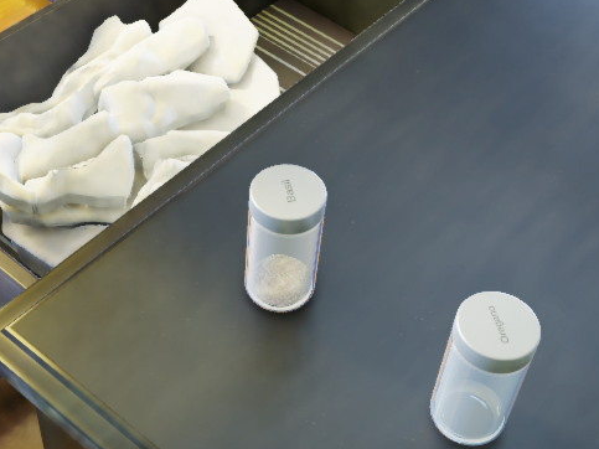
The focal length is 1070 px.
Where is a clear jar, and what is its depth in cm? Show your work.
Pixel: (468, 395)
Edges: (436, 379), (512, 408)
Apparent size = sqrt((512 - 436)^2 + (408 - 379)^2) = 81 px
True size: about 4.4 cm
Distance = focal length * true size / apparent size = 1070 * 4.4 / 81 = 58.1 cm
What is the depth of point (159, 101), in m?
0.899
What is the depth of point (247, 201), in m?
0.729
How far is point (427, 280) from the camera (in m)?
0.690
